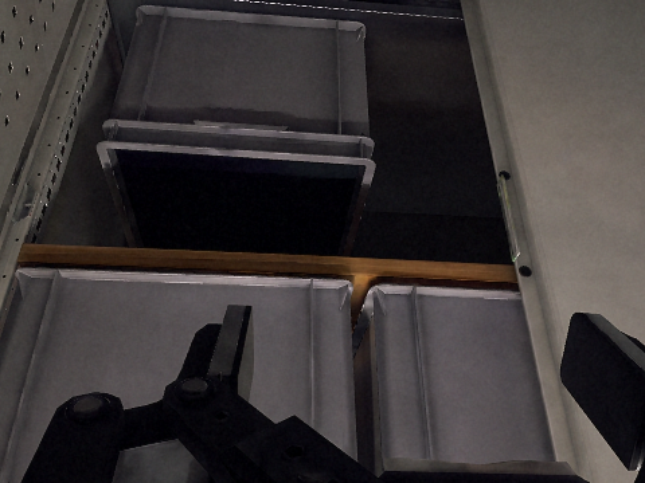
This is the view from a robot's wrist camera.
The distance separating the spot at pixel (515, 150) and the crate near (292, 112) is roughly 0.331 m.
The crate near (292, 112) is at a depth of 0.875 m.
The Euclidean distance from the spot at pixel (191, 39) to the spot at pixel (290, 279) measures 0.503 m.
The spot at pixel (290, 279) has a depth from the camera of 0.668 m.
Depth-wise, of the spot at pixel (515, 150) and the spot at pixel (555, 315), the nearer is the spot at pixel (555, 315).
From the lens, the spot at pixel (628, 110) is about 0.848 m away.
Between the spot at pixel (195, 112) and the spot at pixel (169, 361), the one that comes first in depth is the spot at pixel (169, 361).
